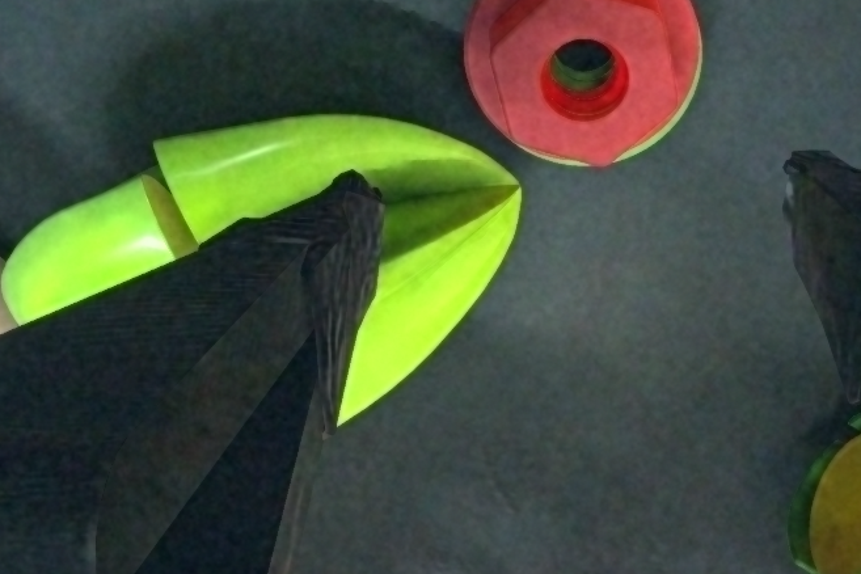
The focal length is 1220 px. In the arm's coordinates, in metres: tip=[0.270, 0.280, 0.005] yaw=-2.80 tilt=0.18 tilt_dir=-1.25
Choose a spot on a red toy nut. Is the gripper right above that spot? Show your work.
Red toy nut: pixel (608, 3)
Spot straight below the gripper: (578, 115)
Gap right in the picture ≈ 0.005 m
Gap up in the picture ≈ 0.016 m
Picture right, in the arm's axes = (cos(yaw), sin(yaw)) = (cos(-2.80), sin(-2.80)) = (-0.942, -0.335)
Picture up, in the arm's axes = (-sin(yaw), cos(yaw)) = (0.335, -0.942)
Move = gap right × picture right + gap up × picture up = 0.005 × (-0.942, -0.335) + 0.016 × (0.335, -0.942) = (0.001, -0.017) m
Goal = tip + move = (0.270, 0.280) + (0.001, -0.017) = (0.271, 0.263) m
Distance to move = √(0.001² + (-0.017)²) = 0.017 m
Lined up (within 0.02 m)? 0.017 < 0.02, so yes
